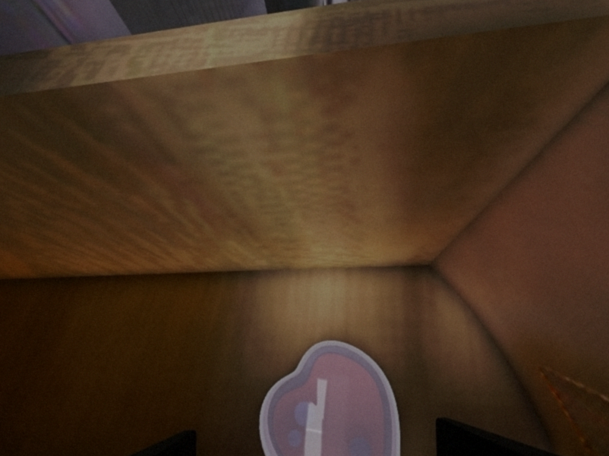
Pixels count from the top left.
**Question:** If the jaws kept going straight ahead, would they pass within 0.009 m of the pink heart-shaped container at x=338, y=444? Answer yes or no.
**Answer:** no

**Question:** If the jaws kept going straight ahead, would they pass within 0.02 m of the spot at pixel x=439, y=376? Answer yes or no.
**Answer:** no

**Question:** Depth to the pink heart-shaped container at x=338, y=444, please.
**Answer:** around 0.089 m

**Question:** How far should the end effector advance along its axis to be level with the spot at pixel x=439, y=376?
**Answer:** around 0.042 m

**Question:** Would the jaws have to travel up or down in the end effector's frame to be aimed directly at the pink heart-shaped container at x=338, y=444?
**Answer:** down

